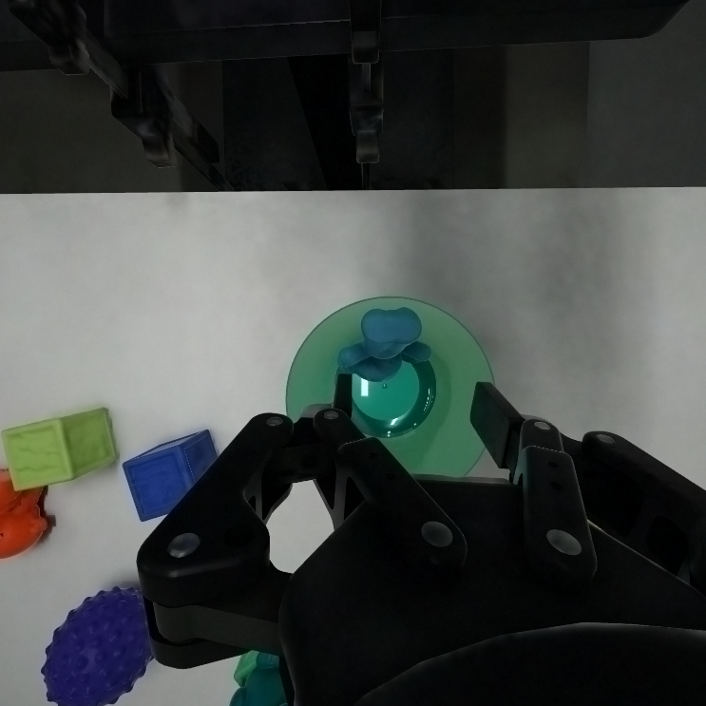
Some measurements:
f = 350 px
Out of the light green block located at x=84, y=446 and the point at x=594, y=486, the one further from the camera is the light green block located at x=84, y=446.
The camera's distance to the purple spiky ball located at x=93, y=630 comes out to 291 mm.
The z-distance from the camera to the point at x=131, y=648 is 297 mm.
The point at x=297, y=607 appears at a camera distance of 61 mm.
The point at x=373, y=96 sits 252 mm from the camera.
The distance from the camera to the point at x=673, y=120 is 633 mm.
The z-distance from the camera to the point at x=260, y=699 is 264 mm.
